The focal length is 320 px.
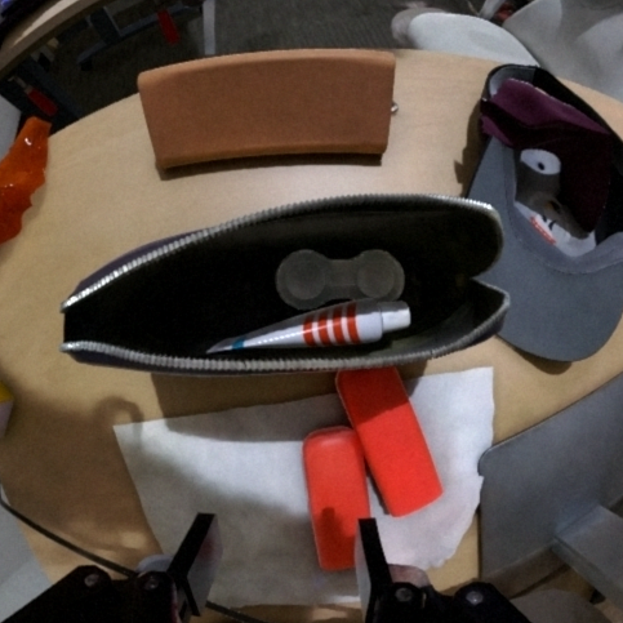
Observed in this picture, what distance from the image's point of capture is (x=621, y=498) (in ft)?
0.653

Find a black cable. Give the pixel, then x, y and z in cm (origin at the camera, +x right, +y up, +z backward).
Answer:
(212, 605), at (-6.7, -19.2, -14.0)

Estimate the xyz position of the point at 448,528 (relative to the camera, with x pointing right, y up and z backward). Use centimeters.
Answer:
(10.1, -15.6, -18.1)

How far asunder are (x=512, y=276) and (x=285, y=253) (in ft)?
0.542

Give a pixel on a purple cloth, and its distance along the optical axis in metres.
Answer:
[581,150], 0.163 metres

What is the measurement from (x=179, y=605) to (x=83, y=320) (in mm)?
101

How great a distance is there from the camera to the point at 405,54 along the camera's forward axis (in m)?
0.221

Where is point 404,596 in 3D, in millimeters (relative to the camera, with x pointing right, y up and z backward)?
(24, -72, -56)

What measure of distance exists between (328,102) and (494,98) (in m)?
0.110

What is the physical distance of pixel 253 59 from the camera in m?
0.148

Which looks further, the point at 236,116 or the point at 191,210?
the point at 191,210

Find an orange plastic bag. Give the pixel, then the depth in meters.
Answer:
[1,212], 0.171 meters

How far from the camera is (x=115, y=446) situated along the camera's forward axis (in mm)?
193

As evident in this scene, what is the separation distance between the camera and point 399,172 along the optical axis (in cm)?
21.3

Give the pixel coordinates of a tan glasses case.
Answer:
[182, 112]

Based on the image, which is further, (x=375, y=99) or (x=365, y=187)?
(x=365, y=187)

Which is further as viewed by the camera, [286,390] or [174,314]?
[286,390]

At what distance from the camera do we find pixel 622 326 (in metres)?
0.216

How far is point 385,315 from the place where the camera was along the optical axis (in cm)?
14.4

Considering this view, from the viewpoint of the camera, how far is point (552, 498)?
0.196 metres

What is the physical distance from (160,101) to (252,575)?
0.343 meters
